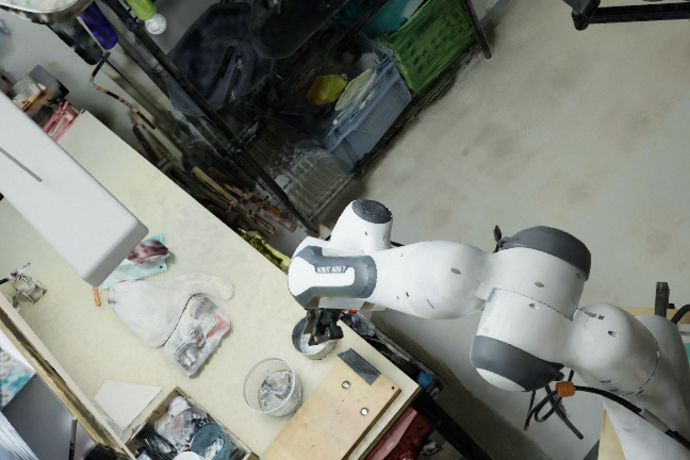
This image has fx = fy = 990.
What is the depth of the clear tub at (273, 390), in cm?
191.6
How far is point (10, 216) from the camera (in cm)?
243.4
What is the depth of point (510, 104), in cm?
320.0
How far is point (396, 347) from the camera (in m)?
2.09
